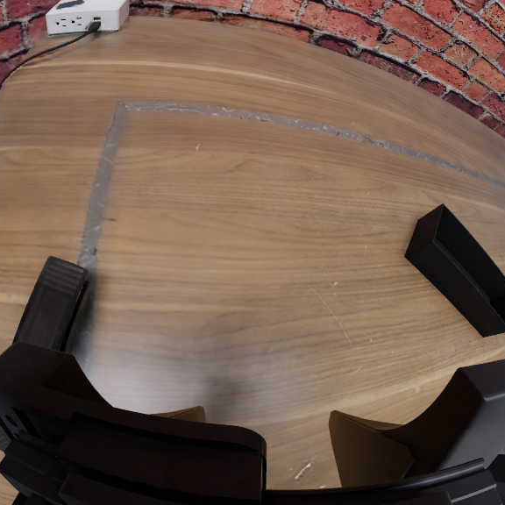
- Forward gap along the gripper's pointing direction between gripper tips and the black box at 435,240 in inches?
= 10.6
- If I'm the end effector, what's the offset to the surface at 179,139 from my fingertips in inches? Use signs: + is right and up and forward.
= (-4.2, 6.0, 8.9)
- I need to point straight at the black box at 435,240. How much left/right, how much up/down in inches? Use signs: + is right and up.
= (9.4, 0.9)
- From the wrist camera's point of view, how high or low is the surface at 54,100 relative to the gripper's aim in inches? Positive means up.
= 9.0
